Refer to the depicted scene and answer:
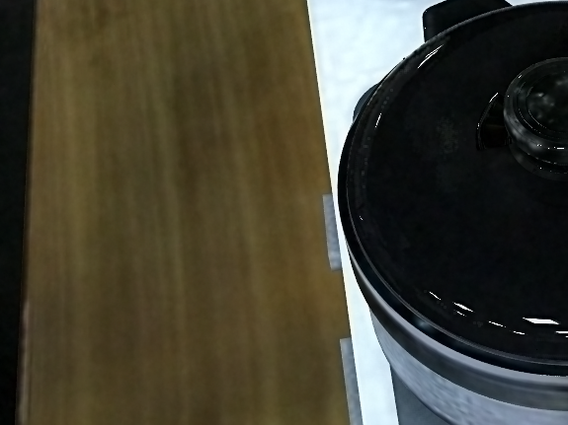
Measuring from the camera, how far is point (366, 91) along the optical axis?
407mm

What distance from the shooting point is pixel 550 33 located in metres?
0.308

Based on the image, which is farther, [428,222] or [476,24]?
[476,24]

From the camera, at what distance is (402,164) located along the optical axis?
0.292 meters

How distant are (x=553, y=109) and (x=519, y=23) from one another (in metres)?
0.047

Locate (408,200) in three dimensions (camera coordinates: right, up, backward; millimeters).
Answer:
(32, 3, -285)

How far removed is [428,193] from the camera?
285mm

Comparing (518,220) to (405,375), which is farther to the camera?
(405,375)

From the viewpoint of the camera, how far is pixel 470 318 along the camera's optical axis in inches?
10.60

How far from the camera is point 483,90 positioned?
300 mm

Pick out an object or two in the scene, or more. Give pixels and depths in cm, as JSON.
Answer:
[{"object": "black lid", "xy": [549, 207], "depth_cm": 27.5}]

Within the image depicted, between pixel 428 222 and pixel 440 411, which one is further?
pixel 440 411

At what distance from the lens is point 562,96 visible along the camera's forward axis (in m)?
0.277

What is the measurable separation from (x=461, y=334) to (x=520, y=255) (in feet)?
0.078

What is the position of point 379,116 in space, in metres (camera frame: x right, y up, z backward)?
(0.026, 0.026, -0.305)

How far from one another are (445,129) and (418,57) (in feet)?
0.097

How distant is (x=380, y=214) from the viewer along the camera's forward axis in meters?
0.287
